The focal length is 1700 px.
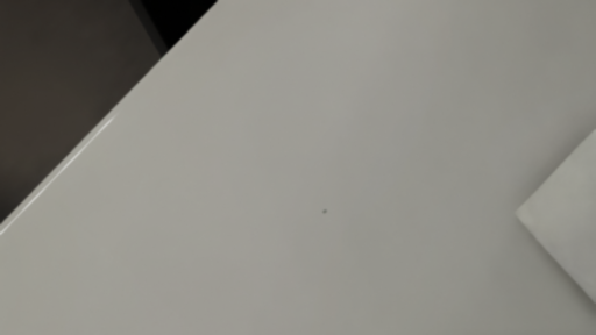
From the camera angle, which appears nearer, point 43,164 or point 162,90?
point 162,90

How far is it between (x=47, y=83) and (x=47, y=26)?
0.191 ft

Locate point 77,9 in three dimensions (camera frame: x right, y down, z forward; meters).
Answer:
(-0.206, -0.147, 1.583)

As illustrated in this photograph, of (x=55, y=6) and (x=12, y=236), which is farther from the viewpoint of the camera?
(x=55, y=6)

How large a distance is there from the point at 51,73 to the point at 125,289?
40.51 inches

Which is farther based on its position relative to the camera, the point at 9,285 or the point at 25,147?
the point at 25,147

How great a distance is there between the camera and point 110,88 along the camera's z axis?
1548 mm

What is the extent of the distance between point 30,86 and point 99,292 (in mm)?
1028

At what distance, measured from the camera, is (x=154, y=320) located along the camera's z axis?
0.55 m

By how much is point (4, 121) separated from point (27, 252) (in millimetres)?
1006

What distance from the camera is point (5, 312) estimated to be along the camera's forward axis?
0.56 meters

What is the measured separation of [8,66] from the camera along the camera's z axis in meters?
1.57

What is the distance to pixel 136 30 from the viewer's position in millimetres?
1565

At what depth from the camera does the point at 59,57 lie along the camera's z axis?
1568 millimetres

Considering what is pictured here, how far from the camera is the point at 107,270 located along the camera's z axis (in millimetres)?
560

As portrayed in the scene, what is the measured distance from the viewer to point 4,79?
5.149 feet

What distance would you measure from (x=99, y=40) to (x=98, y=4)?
37mm

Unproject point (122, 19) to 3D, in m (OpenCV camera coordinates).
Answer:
(-0.162, -0.137, 1.571)

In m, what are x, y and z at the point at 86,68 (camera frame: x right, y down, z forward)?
(-0.194, -0.092, 1.560)

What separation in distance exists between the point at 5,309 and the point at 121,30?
1024 millimetres

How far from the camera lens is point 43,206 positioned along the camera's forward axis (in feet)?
1.88
